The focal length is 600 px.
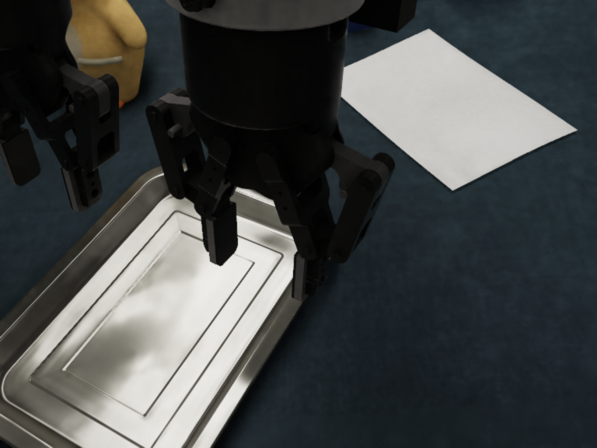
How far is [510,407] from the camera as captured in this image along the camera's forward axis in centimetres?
39.8

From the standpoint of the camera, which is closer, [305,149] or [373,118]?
[305,149]

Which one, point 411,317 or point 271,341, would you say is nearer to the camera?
point 271,341

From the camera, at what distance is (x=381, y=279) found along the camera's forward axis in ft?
1.53

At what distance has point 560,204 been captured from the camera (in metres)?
0.51

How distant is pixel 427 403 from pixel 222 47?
27.4 centimetres

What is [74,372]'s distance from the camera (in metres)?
0.43

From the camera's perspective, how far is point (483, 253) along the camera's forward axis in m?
0.48

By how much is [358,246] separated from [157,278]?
0.16 metres

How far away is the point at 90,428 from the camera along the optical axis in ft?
1.32

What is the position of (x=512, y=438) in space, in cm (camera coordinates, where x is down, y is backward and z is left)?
(13.7, -38.5, -13.7)

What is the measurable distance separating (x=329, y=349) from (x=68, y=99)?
0.795ft

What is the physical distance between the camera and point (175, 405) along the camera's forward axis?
408 millimetres

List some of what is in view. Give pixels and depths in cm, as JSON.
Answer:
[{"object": "white rectangular sheet", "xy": [476, 109], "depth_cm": 58.6}]

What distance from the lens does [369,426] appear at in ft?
1.29

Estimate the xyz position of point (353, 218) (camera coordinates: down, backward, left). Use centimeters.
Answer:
(-0.2, -29.6, -2.7)

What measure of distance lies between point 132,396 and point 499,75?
18.48 inches
